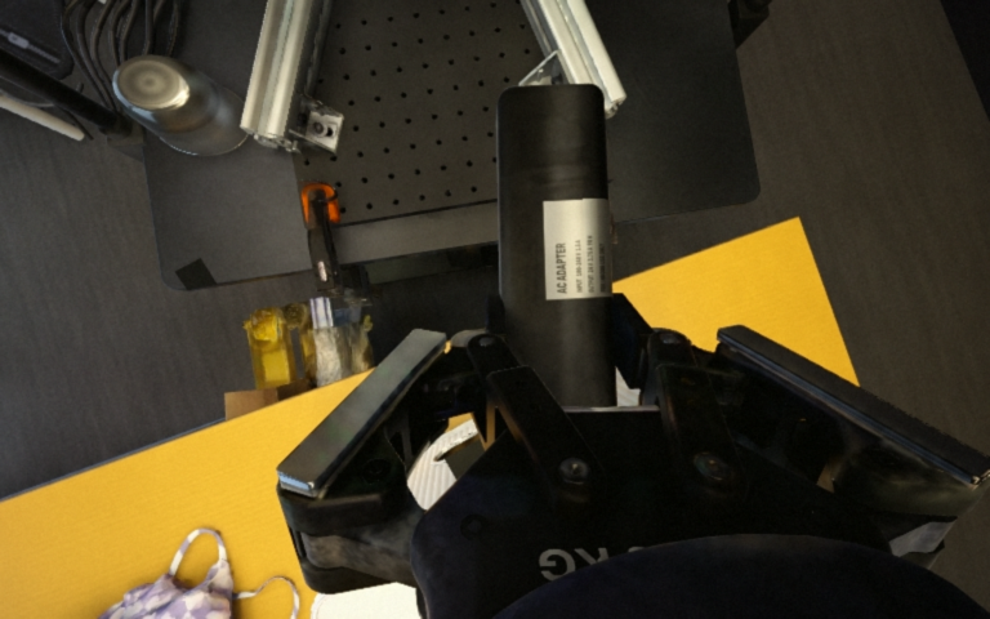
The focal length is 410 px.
Input: how far forward along the approach axis is the metal container at (139,81) relative to the finger tips
Give it in cm. No need to be exact. Just the number.
Output: 24
Input: How far off is the patterned purple cloth at (217,593) from the hand's fingertips in cm? No need to be exact. Just the number.
Output: 42
Input: Relative to where the hand is now, is the metal container at (139,81) left or right?
Output: left
Input: which way in the cam pic up or down so the jaws face the metal container at (139,81)
Output: up
